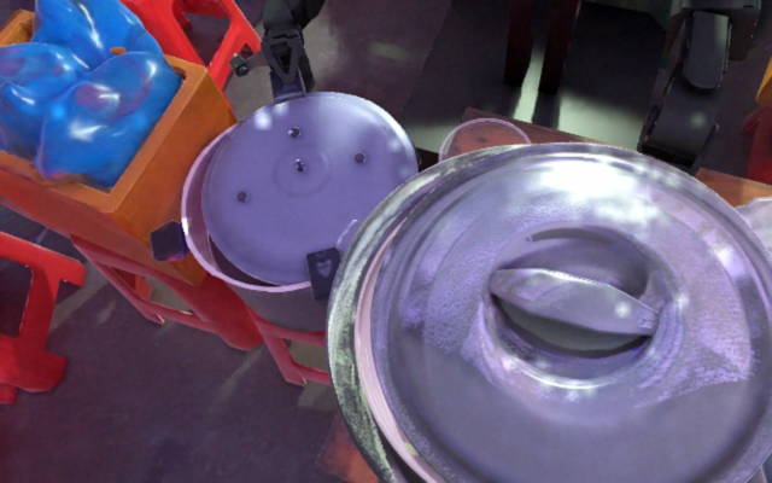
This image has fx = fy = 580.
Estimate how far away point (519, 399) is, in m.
0.406
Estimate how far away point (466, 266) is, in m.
0.455
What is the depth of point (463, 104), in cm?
155.9
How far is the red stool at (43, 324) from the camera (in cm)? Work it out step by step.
Actual size ≈ 40.0 cm
Opposite edges: (43, 247), (43, 390)
Size in pixels = 390 - 247 = 143 px
Distance = focal length * actual size / size in pixels = 580 * 40.0 / 143 = 162.2 cm
